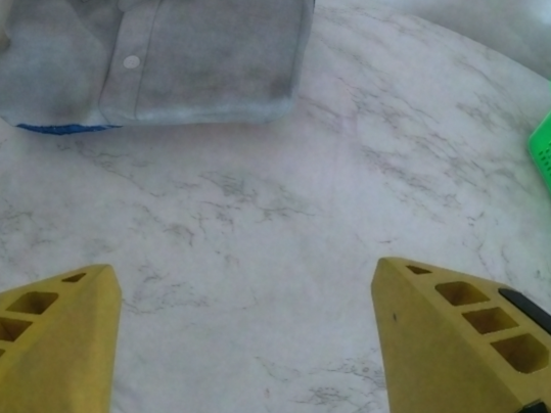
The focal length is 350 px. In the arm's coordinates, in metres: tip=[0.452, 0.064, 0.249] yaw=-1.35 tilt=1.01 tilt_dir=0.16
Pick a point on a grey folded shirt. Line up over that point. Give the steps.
Grey folded shirt: pixel (175, 18)
Going straight down, the gripper lands at: (227, 315)
Error right in the picture ≈ -0.041 m
Error up in the picture ≈ 0.182 m
Picture right, in the arm's axes = (cos(yaw), sin(yaw)) = (cos(-1.35), sin(-1.35)) = (0.219, -0.976)
Picture up, in the arm's axes = (-sin(yaw), cos(yaw)) = (0.976, 0.219)
Move = error right × picture right + error up × picture up = -0.041 × (0.219, -0.976) + 0.182 × (0.976, 0.219) = (0.169, 0.080) m
Goal = tip + move = (0.452, 0.064) + (0.169, 0.080) = (0.621, 0.144) m
Length of the move = √(0.169² + 0.080²) = 0.187 m
Lined up before moving (within 0.02 m)? 0.187 ≥ 0.02, so no
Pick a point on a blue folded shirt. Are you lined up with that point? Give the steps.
Blue folded shirt: pixel (56, 132)
Going straight down, the gripper lands at: (227, 315)
Error right in the picture ≈ -0.143 m
Error up in the picture ≈ 0.136 m
Picture right, in the arm's axes = (cos(yaw), sin(yaw)) = (cos(-1.35), sin(-1.35)) = (0.219, -0.976)
Picture up, in the arm's axes = (-sin(yaw), cos(yaw)) = (0.976, 0.219)
Move = error right × picture right + error up × picture up = -0.143 × (0.219, -0.976) + 0.136 × (0.976, 0.219) = (0.101, 0.169) m
Goal = tip + move = (0.452, 0.064) + (0.101, 0.169) = (0.553, 0.233) m
Length of the move = √(0.101² + 0.169²) = 0.197 m
Lined up (within 0.02 m)? 0.197 ≥ 0.02, so no
